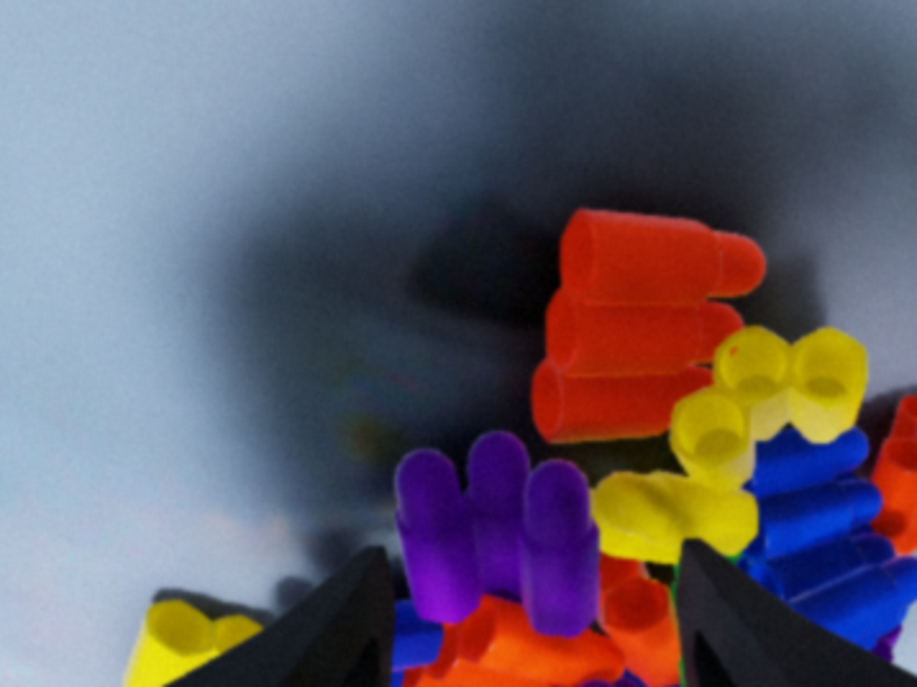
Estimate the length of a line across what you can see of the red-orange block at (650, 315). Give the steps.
Physical size ≈ 4.1 cm
Edge pixels: (626, 438), (670, 218)
Size in the image = √((670 − 626)² + (438 − 218)²) = 224 px
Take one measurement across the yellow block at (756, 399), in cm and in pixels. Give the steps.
Physical size ≈ 4.0 cm
Edge pixels: (671, 442), (863, 346)
Size in the image = √((863 − 671)² + (442 − 346)²) = 215 px
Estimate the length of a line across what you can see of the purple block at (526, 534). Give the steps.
Physical size ≈ 3.7 cm
Edge pixels: (397, 534), (599, 534)
Size in the image = 599 − 397 = 202 px
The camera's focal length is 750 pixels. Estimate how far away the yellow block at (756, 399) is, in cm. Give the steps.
Distance from the camera = focal length × physical size ÷ size in the image = 750 × 4.0 ÷ 215 = 14.0 cm
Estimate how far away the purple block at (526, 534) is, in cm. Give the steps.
Distance from the camera = focal length × physical size ÷ size in the image = 750 × 3.7 ÷ 202 = 13.7 cm
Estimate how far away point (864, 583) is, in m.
0.15
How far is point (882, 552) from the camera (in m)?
0.16
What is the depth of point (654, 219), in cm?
12.7
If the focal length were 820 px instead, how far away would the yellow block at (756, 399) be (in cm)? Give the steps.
Distance from the camera = focal length × physical size ÷ size in the image = 820 × 4.0 ÷ 215 = 15.3 cm
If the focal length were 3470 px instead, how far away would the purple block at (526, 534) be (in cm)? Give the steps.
Distance from the camera = focal length × physical size ÷ size in the image = 3470 × 3.7 ÷ 202 = 63.6 cm
